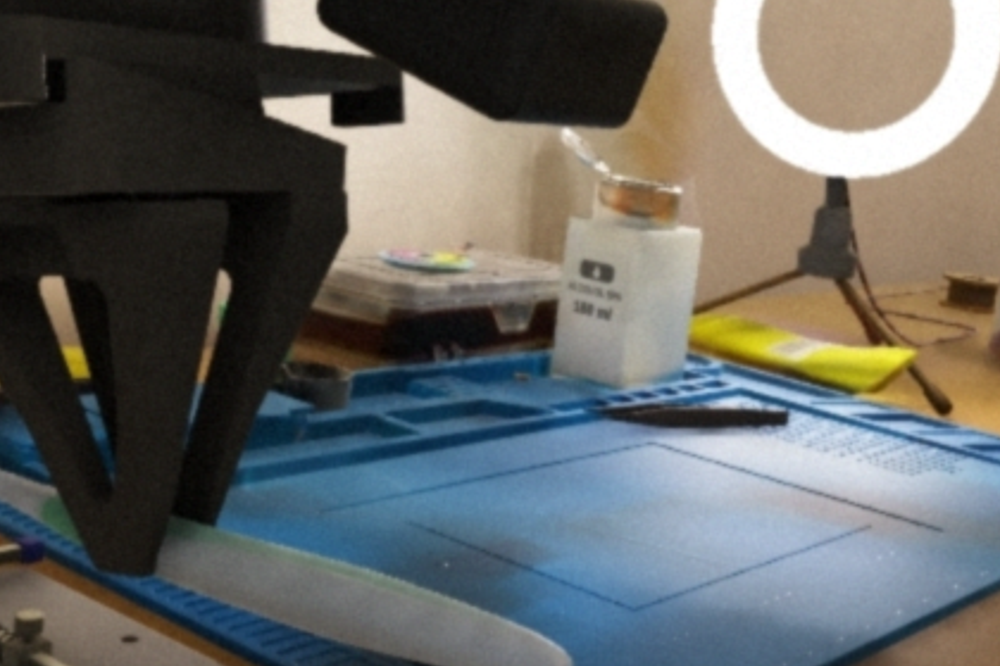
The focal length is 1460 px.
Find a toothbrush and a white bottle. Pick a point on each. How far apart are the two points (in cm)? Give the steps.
Toothbrush: at (317, 602), depth ≈ 26.5 cm
White bottle: at (646, 315), depth ≈ 72.1 cm
Offset in the image plane ≈ 9.8 cm
Depth offset = 72.1 − 26.5 = 45.6 cm
Straight-line distance = √(offset in the image plane² + depth offset²) = √(9.8² + 45.6²) = 46.6 cm
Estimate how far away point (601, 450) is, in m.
0.615
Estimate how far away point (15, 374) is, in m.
0.282
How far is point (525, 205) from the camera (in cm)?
92.0
